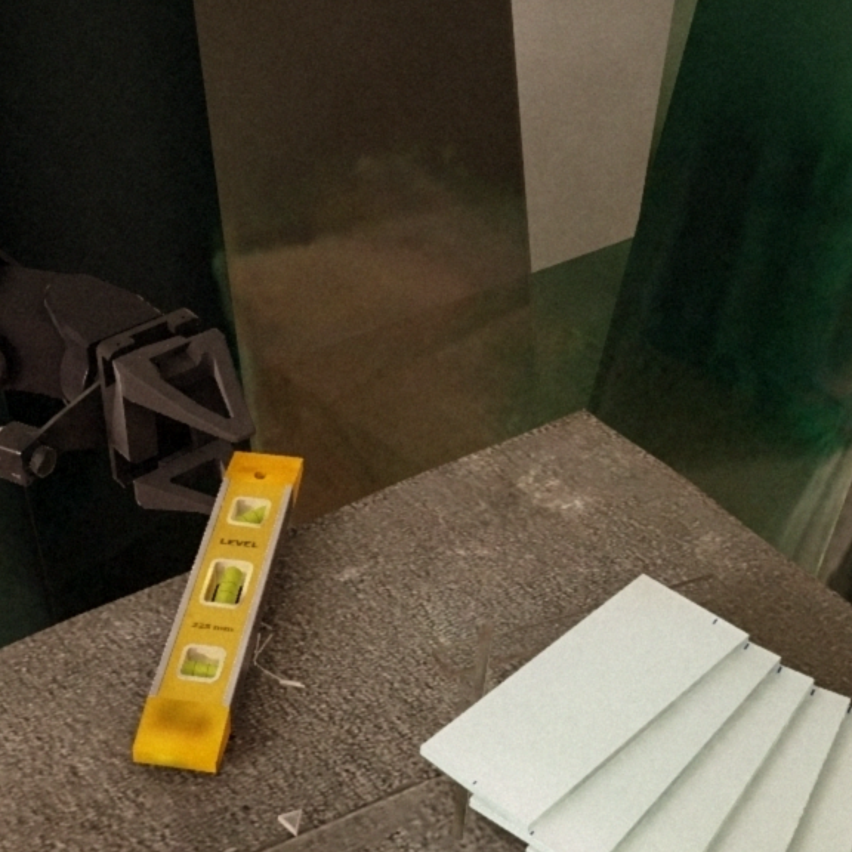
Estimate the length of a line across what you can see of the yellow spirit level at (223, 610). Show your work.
Real size ≈ 4.1 cm
Endpoints: (182, 599), (259, 621)
Size in the image = √((259 - 182)² + (621 - 599)²) = 80 px
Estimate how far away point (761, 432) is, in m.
1.709
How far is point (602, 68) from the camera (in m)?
2.224
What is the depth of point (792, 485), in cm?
168.6
